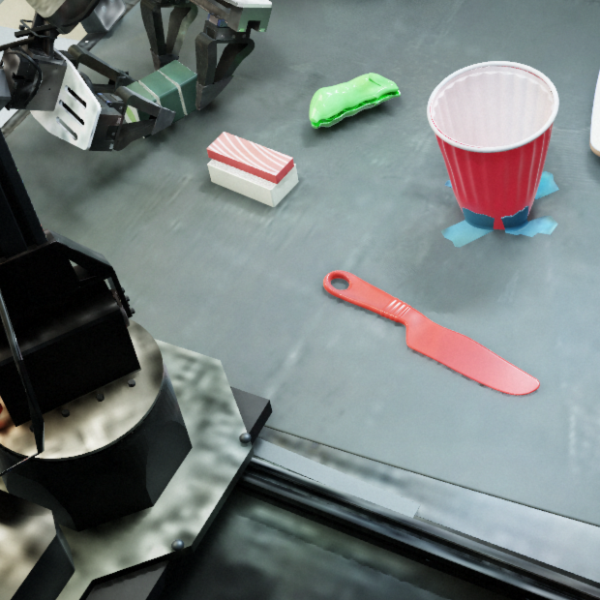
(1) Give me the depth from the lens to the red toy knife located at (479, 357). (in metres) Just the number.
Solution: 0.895
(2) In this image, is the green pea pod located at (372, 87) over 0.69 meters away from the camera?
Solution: Yes.
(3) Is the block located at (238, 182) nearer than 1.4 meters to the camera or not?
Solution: Yes.
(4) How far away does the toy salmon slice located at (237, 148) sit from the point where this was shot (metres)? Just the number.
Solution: 1.042
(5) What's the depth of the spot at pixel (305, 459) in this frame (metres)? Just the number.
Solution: 0.857
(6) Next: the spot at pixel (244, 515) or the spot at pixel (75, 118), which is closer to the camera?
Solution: spot at pixel (244, 515)
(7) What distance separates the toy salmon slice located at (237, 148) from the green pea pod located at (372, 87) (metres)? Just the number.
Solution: 0.139
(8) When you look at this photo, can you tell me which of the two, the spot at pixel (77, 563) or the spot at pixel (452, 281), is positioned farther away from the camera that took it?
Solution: spot at pixel (452, 281)
